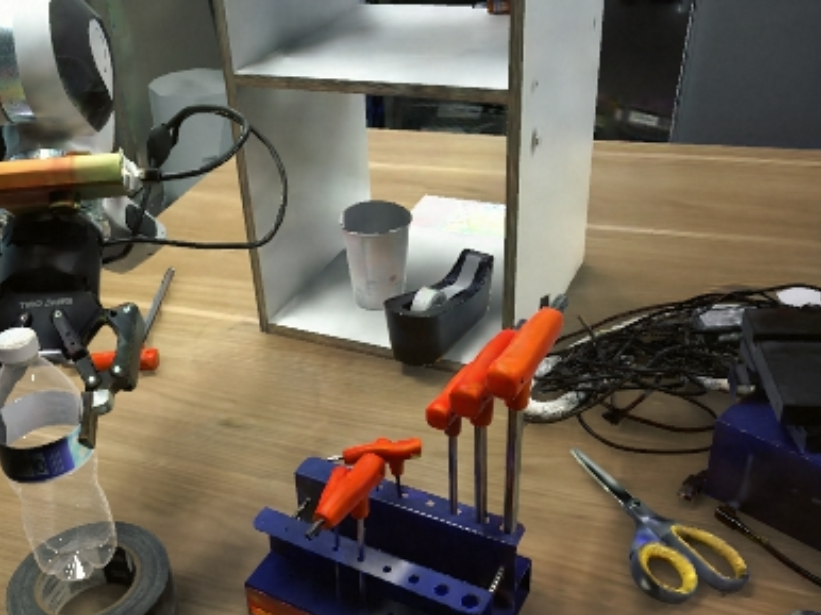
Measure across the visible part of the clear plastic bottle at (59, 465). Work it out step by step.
Physical size ≈ 6.3 cm
Endpoints: (6, 480), (97, 456)
Apparent size = √((97 − 6)² + (480 − 456)²) = 94 px
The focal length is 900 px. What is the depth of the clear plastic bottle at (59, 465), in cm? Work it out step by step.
Distance = focal length × physical size / apparent size = 900 × 6.3 / 94 = 60.3 cm
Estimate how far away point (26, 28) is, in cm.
61.7
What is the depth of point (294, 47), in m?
0.983
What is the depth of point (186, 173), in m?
0.623
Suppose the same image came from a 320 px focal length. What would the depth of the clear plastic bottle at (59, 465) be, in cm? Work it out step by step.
Distance = focal length × physical size / apparent size = 320 × 6.3 / 94 = 21.4 cm
